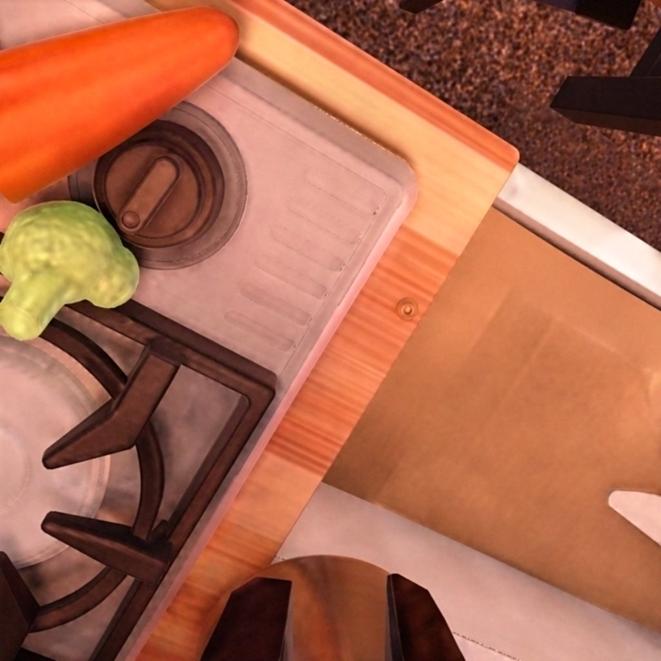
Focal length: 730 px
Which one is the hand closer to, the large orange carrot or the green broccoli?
green broccoli
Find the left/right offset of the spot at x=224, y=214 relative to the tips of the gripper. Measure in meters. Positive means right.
-0.031
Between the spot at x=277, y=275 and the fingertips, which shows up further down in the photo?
the fingertips
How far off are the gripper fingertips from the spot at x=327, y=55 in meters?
0.153
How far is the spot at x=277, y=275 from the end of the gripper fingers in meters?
0.098
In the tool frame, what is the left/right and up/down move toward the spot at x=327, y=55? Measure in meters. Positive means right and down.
-0.002, -0.132
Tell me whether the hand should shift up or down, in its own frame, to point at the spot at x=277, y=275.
up
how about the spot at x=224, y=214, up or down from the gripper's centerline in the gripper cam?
up
